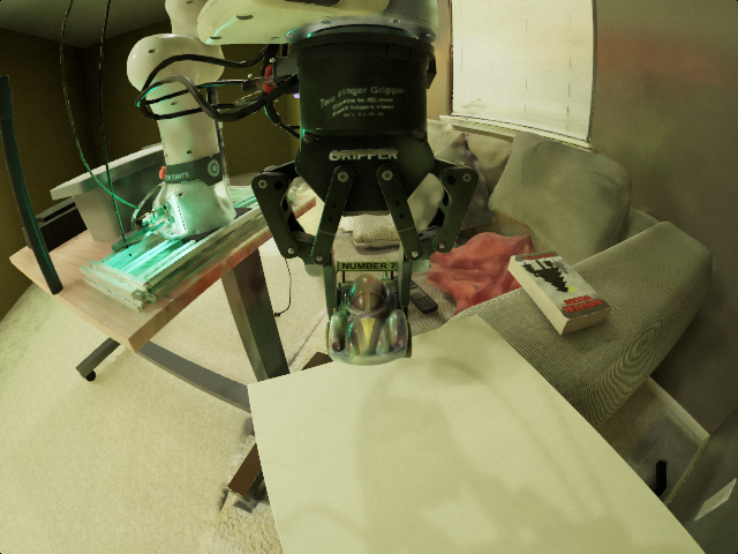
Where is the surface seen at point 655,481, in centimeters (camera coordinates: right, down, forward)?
(100.5, 71.8, 61.3)

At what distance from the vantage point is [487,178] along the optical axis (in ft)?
3.93

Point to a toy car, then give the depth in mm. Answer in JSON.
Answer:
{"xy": [374, 308], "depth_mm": 217}

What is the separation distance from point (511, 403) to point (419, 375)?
88mm

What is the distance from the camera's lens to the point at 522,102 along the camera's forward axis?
4.607 feet

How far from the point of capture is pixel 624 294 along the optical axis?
1.517 feet

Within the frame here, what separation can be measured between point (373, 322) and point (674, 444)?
1.43 m

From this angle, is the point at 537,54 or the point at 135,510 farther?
the point at 537,54

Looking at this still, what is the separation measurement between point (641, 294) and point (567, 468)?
0.48 metres

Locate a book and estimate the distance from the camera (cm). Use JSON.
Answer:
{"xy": [552, 285], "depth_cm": 45.1}

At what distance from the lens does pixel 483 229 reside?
122.6 cm

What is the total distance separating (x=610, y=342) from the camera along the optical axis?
38.5cm

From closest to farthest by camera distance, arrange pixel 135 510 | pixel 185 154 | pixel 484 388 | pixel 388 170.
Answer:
pixel 388 170, pixel 484 388, pixel 185 154, pixel 135 510

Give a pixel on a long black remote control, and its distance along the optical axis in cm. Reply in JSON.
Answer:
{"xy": [427, 306], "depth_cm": 88.2}

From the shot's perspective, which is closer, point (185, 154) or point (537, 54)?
point (185, 154)

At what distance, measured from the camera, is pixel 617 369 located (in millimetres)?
369

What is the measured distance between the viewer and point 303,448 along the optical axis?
21.6 cm

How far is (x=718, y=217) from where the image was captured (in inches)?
23.65

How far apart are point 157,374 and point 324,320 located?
33.89 inches

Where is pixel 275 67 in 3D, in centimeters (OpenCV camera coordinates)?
(-7.4, -16.5, 20.5)
